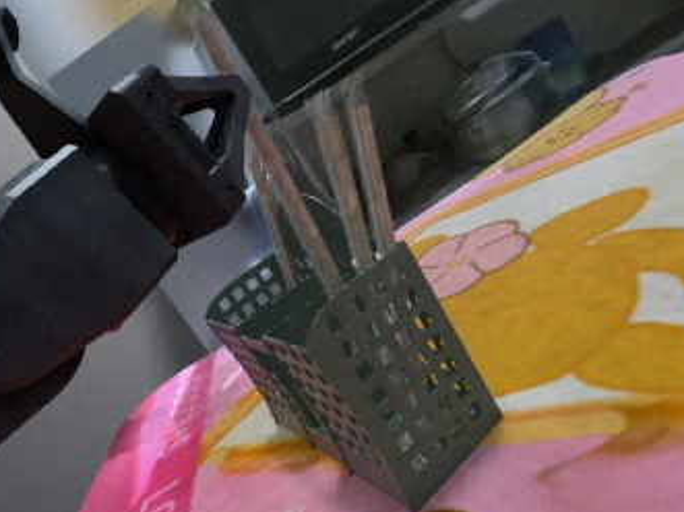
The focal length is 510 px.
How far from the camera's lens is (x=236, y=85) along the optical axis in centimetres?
26.3

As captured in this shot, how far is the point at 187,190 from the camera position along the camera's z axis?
189 mm

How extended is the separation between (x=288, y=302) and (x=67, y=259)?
0.750ft

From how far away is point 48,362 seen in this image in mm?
141

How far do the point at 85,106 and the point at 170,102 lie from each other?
1063mm

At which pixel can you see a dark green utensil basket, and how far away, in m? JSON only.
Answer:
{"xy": [358, 428], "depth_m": 0.284}

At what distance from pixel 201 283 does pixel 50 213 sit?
1.03 metres

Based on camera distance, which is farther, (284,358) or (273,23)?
(273,23)

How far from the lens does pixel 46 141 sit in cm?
19.7

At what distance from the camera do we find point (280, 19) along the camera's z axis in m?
1.06

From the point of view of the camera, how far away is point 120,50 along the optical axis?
1071 mm

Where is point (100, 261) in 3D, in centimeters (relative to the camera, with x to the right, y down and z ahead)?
(-8.2, 0.2, 16.0)

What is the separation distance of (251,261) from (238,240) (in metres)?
0.06

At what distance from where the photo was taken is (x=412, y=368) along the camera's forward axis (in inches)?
11.28

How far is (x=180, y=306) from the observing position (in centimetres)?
115.4

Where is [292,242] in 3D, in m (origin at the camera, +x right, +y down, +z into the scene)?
(-0.040, -0.010, 0.391)

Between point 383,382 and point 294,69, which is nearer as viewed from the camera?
point 383,382

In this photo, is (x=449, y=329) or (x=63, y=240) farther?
(x=449, y=329)
